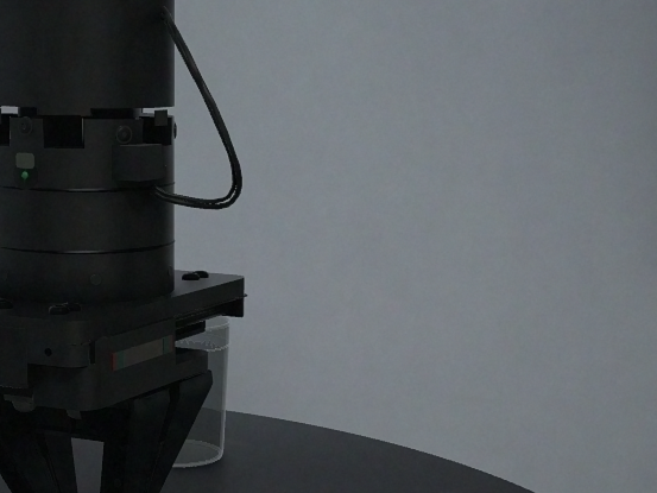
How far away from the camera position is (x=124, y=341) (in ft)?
1.45

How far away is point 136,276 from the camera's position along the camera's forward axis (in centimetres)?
46.2

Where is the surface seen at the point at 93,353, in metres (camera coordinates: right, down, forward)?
(-0.065, 0.030, 0.431)

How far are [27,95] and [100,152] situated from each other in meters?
0.03

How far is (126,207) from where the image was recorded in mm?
457

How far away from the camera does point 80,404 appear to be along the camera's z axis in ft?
1.42

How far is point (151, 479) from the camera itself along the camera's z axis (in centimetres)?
48.1

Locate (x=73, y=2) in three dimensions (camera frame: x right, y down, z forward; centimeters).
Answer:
(-7.2, -6.9, 44.5)

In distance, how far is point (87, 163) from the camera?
0.45m

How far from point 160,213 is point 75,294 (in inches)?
1.42

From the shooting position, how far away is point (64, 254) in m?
0.45

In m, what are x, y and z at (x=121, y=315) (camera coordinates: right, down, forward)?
(-0.059, 0.020, 0.444)

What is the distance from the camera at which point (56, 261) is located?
0.45 metres

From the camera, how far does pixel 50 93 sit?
0.45 metres
